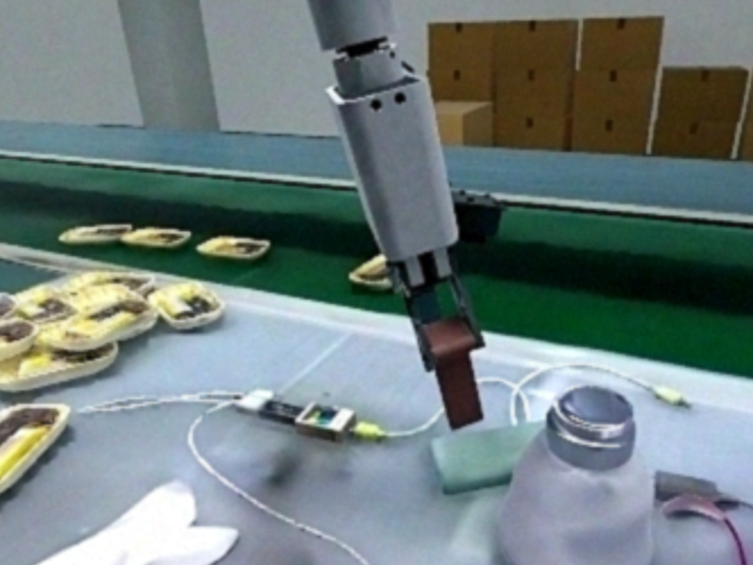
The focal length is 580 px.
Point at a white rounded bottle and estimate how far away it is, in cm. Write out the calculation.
Pixel: (581, 491)
Edge pixels: (505, 494), (653, 494)
Apparent size = 653 − 505 = 148 px
Actual size ≈ 8.0 cm
Distance = focal length × actual size / apparent size = 580 × 8.0 / 148 = 31.4 cm
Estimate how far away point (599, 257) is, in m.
0.796
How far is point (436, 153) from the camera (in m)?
0.276
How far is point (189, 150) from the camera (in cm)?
154.6
